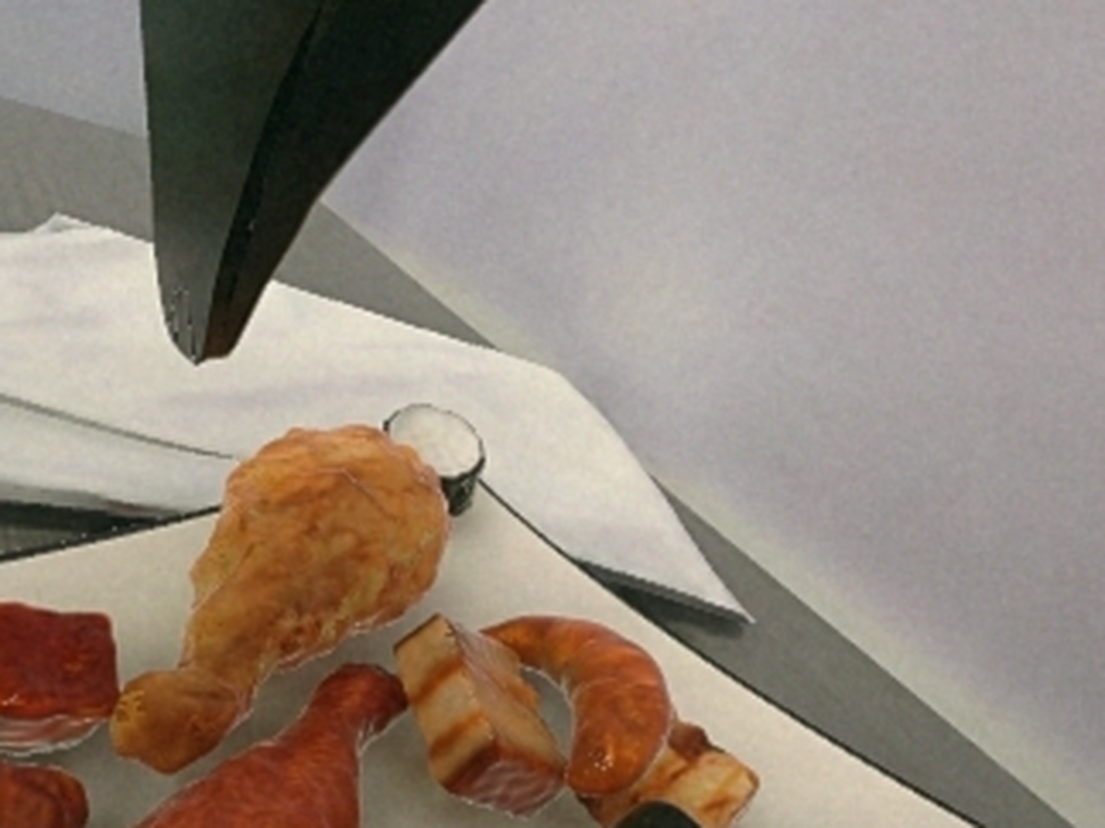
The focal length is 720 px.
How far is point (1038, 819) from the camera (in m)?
0.234
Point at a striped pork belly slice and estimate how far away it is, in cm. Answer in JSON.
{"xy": [456, 686], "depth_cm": 13.8}
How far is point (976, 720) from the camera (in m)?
0.290
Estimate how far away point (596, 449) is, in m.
0.327
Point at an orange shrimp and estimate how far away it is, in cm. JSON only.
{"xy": [638, 692], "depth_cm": 15.1}
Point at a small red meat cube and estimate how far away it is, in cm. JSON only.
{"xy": [11, 662], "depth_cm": 11.2}
